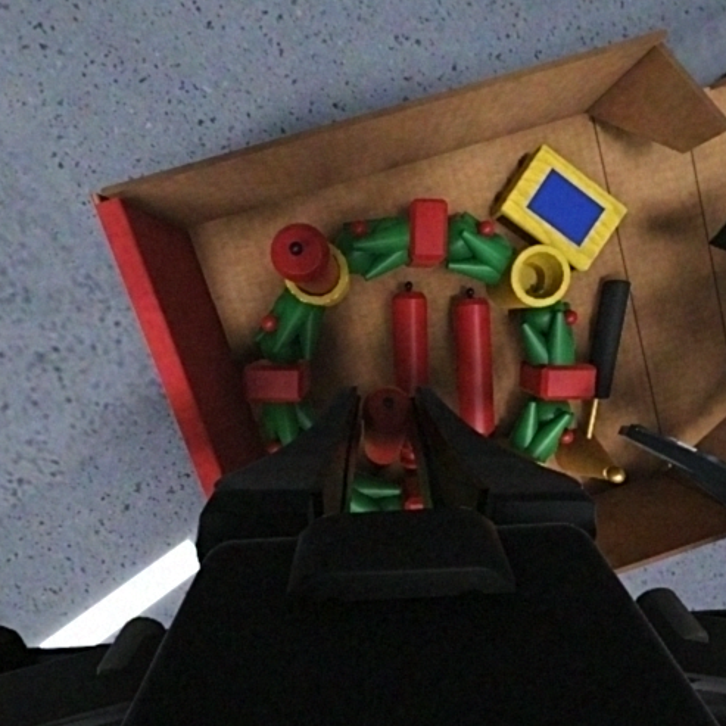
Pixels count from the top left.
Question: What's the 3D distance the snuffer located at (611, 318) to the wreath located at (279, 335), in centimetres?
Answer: 14.8 centimetres

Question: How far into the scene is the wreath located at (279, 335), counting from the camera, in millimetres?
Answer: 132 millimetres

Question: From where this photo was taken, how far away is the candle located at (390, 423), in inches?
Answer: 3.9 inches

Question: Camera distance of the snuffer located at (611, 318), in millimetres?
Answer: 144 millimetres

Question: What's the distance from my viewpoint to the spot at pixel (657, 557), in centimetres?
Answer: 12.7 centimetres

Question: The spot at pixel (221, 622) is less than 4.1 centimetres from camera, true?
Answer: yes

